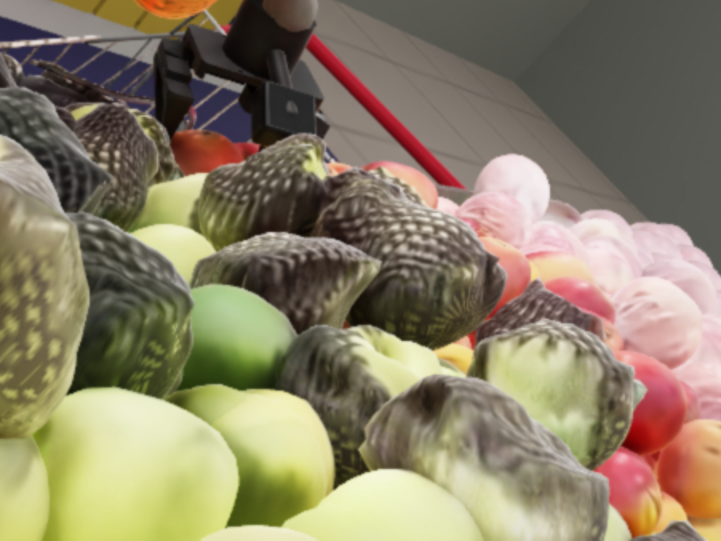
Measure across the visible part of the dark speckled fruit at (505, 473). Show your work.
Physical span ≈ 10.0 cm
Opposite edges: (388, 401), (605, 535)
Span in pixels = √((605 - 388)² + (535 - 401)²) = 255 px
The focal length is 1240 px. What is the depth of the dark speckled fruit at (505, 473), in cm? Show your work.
Depth = focal length · physical span / span in pixels = 1240 · 10.0 / 255 = 48.6 cm
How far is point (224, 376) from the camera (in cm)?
56.0
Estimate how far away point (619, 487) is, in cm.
88.0
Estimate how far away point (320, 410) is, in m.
0.553
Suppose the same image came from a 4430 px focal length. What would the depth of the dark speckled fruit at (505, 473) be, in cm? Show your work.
Depth = focal length · physical span / span in pixels = 4430 · 10.0 / 255 = 173.7 cm
